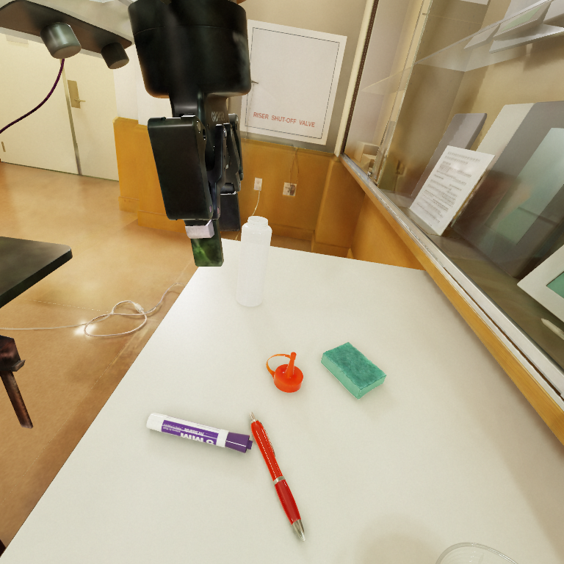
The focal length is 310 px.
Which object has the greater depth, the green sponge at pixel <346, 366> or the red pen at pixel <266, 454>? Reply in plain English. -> Between the green sponge at pixel <346, 366> and the red pen at pixel <266, 454>, the one lying at greater depth is the green sponge.
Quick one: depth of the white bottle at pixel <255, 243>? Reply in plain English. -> Looking through the camera, the white bottle at pixel <255, 243> is about 20.6 inches away.
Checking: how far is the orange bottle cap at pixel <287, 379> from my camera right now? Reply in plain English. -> The camera is separated from the orange bottle cap at pixel <287, 379> by 16.9 inches.
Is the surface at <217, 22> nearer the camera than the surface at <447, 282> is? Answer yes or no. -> yes
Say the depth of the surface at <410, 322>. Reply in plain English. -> The distance from the camera to the surface at <410, 322> is 24.7 inches.
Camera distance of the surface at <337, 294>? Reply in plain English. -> The surface at <337, 294> appears at a camera distance of 27.0 inches.
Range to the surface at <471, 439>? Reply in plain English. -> The distance between the lens and the surface at <471, 439> is 15.9 inches.
